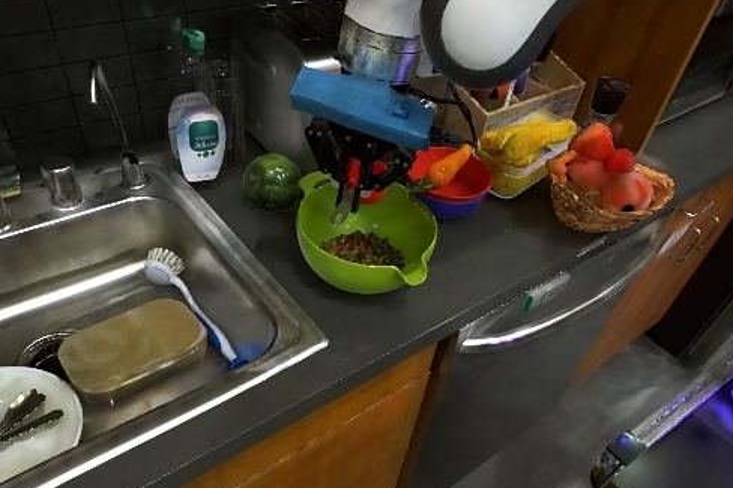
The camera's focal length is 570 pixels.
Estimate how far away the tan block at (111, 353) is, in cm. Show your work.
Actual size ≈ 20.3 cm
Opposite edges: (59, 379), (201, 309)
Apparent size = sqrt((201 - 59)^2 + (379 - 309)^2) = 158 px
Distance from the camera = focal length * actual size / apparent size = 570 * 20.3 / 158 = 73.2 cm
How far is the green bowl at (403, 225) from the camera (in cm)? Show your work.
Actual size ≈ 18.8 cm
Opposite edges: (296, 226), (433, 245)
Apparent size = sqrt((433 - 296)^2 + (245 - 226)^2) = 138 px
Distance from the camera = focal length * actual size / apparent size = 570 * 18.8 / 138 = 77.7 cm
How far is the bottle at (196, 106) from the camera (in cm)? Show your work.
Actual size ≈ 20.1 cm
Opposite edges: (196, 55), (196, 190)
Apparent size = 190 - 55 = 135 px
Distance from the camera = focal length * actual size / apparent size = 570 * 20.1 / 135 = 84.9 cm
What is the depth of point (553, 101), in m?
1.113
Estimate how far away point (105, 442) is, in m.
0.583
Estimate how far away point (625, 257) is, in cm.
109.9
